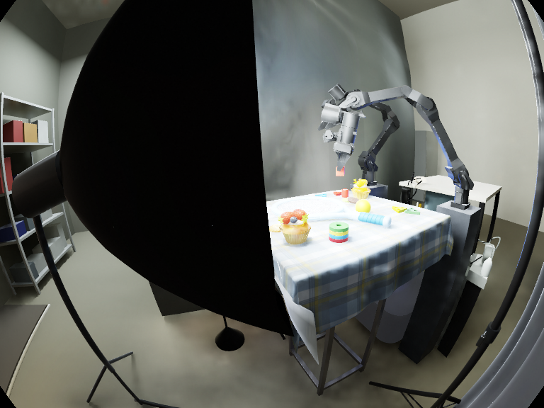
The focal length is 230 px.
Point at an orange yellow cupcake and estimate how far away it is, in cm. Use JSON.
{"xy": [363, 193], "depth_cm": 76.5}
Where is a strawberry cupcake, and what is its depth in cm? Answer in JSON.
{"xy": [295, 223], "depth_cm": 45.2}
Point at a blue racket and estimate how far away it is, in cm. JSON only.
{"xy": [278, 207], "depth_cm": 72.3}
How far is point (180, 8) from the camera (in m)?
0.20
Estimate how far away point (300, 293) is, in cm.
34.9
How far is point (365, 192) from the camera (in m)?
0.76
